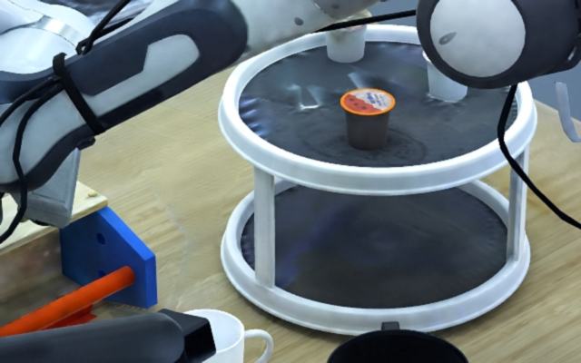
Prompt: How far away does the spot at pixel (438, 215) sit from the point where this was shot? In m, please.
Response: Approx. 2.36 meters

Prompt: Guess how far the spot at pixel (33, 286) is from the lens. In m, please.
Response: Approx. 2.27 meters

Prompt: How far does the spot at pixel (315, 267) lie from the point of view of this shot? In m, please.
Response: Approx. 2.27 meters

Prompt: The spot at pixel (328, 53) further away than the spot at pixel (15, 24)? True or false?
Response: True

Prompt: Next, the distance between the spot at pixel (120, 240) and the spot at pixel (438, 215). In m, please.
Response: Approx. 0.36 meters

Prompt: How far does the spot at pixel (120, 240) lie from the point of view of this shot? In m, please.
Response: Approx. 2.19 meters

